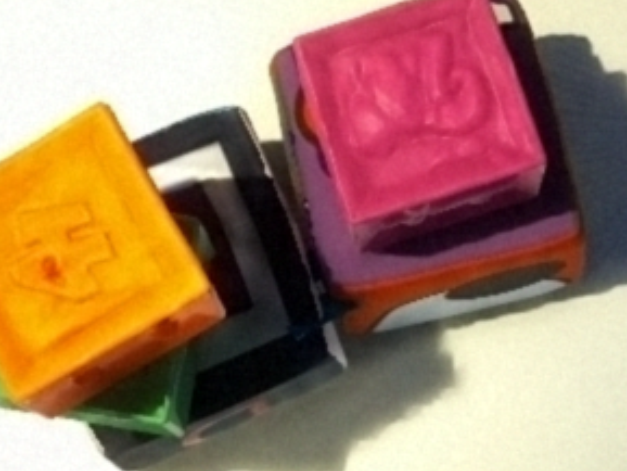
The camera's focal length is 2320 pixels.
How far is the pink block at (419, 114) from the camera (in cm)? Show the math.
True size ~ 5.5 cm
Endpoints: (321, 147), (520, 82)
Size in pixels = sqrt((520 - 321)**2 + (147 - 82)**2) = 209 px
Distance from the camera = focal length * true size / size in pixels = 2320 * 5.5 / 209 = 61.1 cm
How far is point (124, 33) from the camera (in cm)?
74.8
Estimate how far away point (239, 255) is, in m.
0.65
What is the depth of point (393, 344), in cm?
72.8
